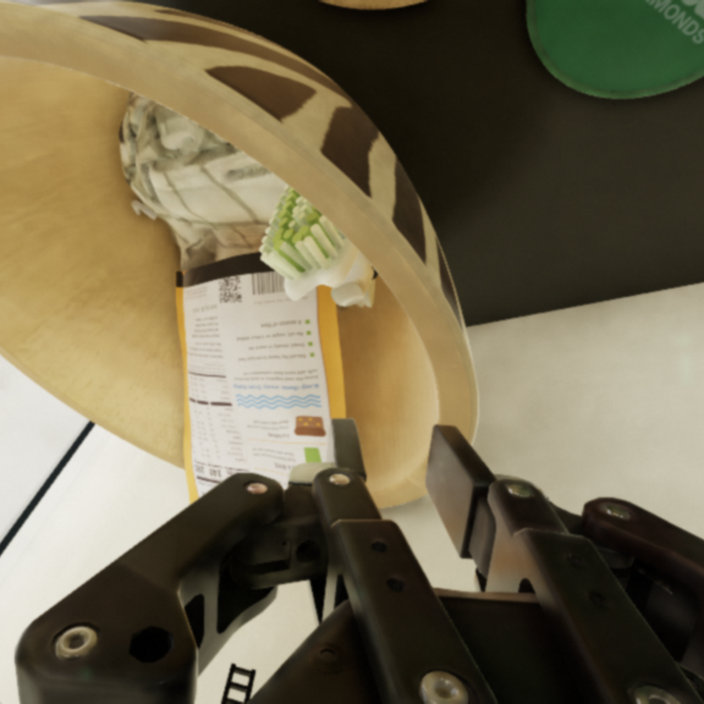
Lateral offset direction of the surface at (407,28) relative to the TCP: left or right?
right
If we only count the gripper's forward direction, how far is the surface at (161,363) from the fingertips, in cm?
22.7
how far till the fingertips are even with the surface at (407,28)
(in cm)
12.3
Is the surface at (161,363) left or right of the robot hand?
left
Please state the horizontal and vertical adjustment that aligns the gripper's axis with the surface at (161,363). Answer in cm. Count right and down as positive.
(-13.2, 3.7)
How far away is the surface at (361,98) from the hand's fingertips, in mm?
201
